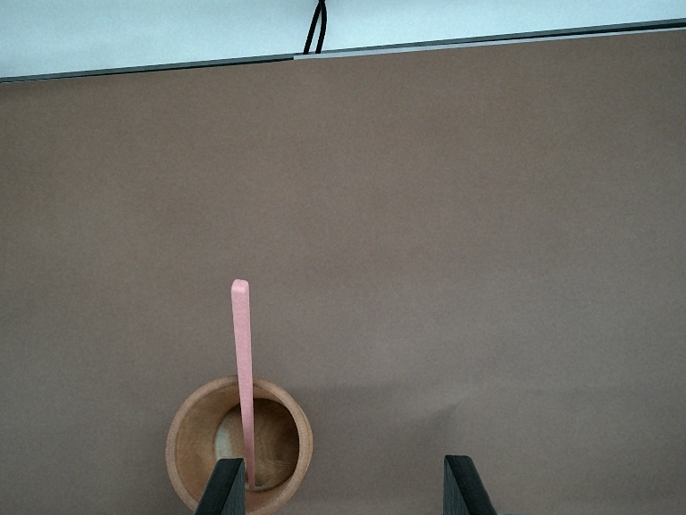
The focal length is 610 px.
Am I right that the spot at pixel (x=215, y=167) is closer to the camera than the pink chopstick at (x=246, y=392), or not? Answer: no
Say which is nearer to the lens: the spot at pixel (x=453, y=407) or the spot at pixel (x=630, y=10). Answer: The spot at pixel (x=453, y=407) is in front.
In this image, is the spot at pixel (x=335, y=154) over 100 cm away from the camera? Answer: no
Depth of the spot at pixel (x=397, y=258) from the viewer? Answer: Estimated at 50.7 cm.
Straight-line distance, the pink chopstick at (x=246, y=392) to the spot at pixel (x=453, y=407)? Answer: About 19.8 cm apart.
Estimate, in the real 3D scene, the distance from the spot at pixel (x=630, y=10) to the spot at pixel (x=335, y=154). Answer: Around 33.6 cm, point to point.
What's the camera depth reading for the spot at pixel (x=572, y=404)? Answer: Around 47.9 cm.
